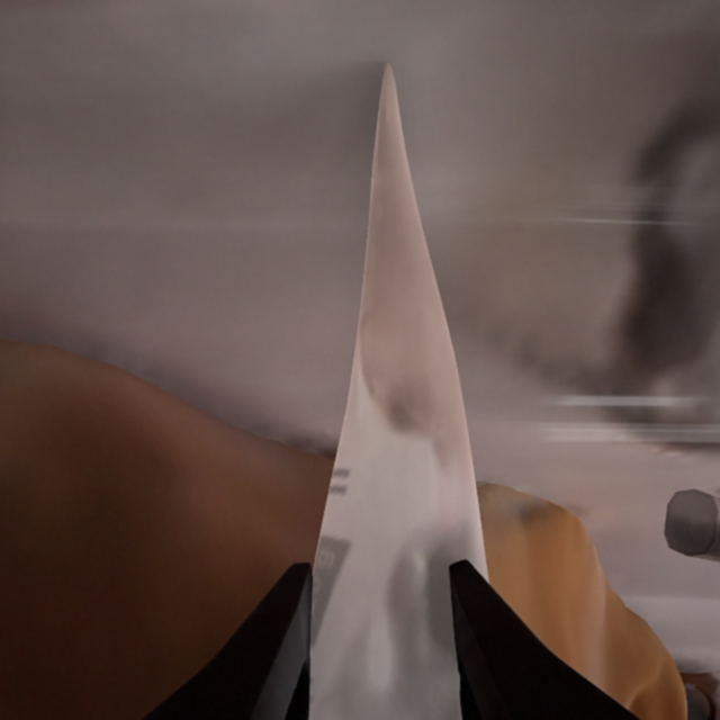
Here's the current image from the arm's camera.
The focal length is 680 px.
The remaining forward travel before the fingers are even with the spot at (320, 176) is 91 mm.
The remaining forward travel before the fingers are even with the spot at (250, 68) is 72 mm.
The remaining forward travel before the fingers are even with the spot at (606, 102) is 72 mm.
